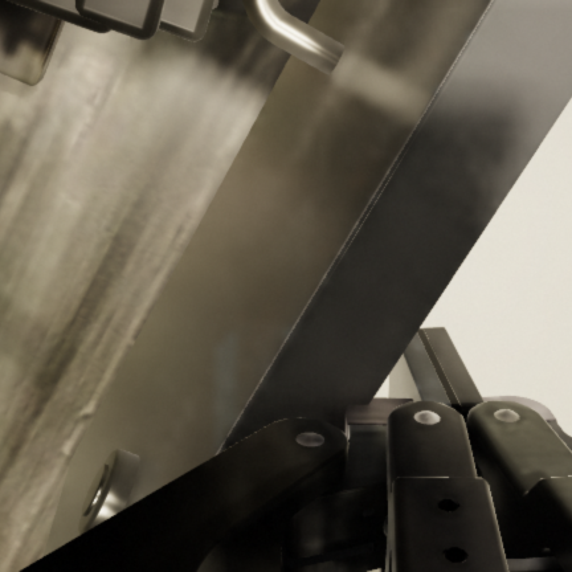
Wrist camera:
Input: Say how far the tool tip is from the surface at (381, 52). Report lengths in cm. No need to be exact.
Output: 6
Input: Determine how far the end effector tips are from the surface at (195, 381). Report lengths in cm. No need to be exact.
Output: 5
